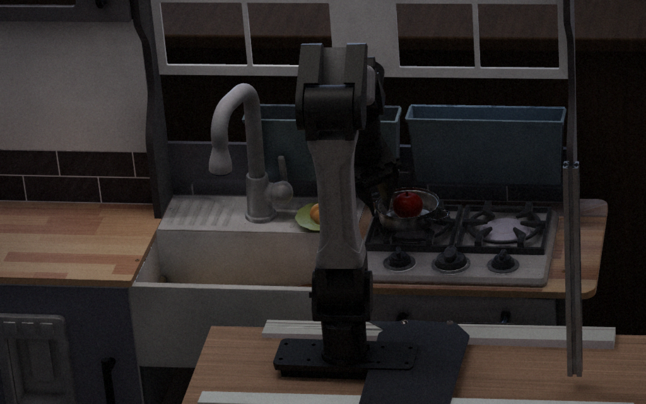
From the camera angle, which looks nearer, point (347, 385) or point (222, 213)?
point (347, 385)

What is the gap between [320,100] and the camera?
3.18 meters

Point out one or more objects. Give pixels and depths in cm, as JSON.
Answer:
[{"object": "red apple", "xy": [400, 204], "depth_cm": 363.3}, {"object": "faucet", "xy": [232, 101], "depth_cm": 359.0}, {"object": "stove knob", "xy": [395, 256], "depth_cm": 356.8}]

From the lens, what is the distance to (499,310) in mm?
3542

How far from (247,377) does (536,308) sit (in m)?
0.47

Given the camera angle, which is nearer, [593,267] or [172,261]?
[593,267]

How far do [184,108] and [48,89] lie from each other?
27.2 centimetres

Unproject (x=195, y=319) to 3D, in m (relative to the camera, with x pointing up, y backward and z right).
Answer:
(-0.180, -3.632, -0.196)

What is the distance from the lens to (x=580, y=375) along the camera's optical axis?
10.671 ft

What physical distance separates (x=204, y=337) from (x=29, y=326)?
0.28 metres

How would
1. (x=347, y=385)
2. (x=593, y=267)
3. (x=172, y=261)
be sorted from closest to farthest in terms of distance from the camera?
(x=347, y=385) < (x=593, y=267) < (x=172, y=261)

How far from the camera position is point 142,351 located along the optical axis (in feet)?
12.07

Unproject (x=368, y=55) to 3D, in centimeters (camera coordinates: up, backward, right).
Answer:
(22.8, -367.0, 7.0)

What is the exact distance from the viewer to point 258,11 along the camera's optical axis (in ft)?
12.86

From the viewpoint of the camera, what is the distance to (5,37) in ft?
12.24

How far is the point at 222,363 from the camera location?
3.39 m

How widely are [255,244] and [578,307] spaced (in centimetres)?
71.2

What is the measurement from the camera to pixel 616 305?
13.036ft
